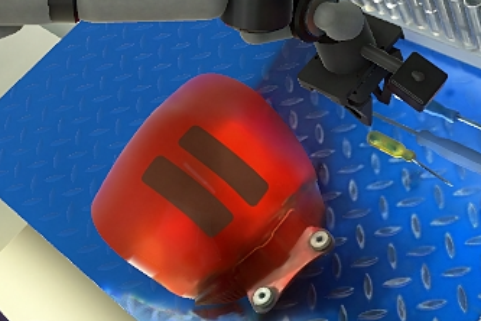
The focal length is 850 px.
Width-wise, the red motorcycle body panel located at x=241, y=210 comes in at 9.0 inches.
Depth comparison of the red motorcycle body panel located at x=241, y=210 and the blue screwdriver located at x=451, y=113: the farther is the blue screwdriver.
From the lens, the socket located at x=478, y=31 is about 37.9 inches away.
